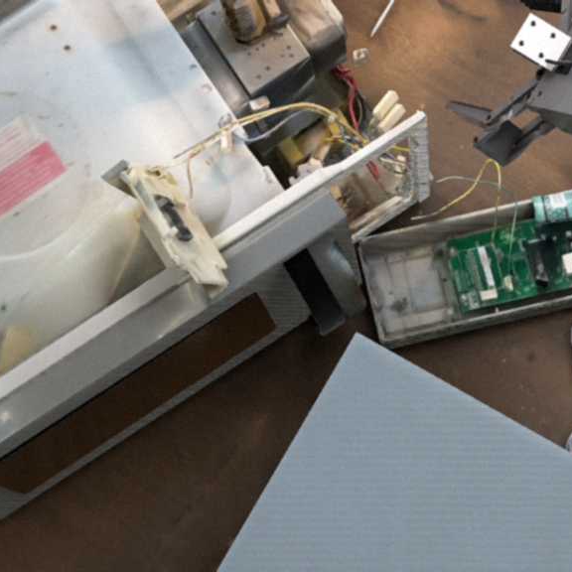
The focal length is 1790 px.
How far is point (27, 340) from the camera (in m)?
1.449
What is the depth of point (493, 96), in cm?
173.9
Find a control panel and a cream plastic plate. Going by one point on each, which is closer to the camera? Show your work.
Control panel: pixel (407, 294), depth ≈ 170.1 cm
Cream plastic plate: pixel (159, 193), depth ≈ 139.2 cm
Compare the depths: 139.2 < 170.1
Closer to the camera: cream plastic plate
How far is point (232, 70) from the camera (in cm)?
150.2
